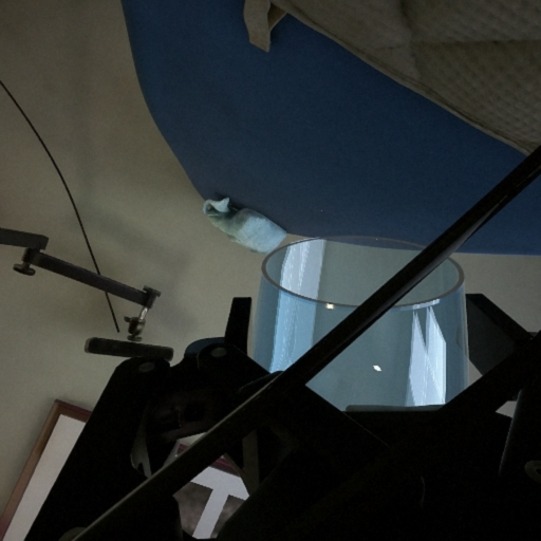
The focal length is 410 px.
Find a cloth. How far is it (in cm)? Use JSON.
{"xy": [227, 215], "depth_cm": 71.2}
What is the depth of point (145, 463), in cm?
9.1
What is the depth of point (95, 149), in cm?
90.0
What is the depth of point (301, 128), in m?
0.290
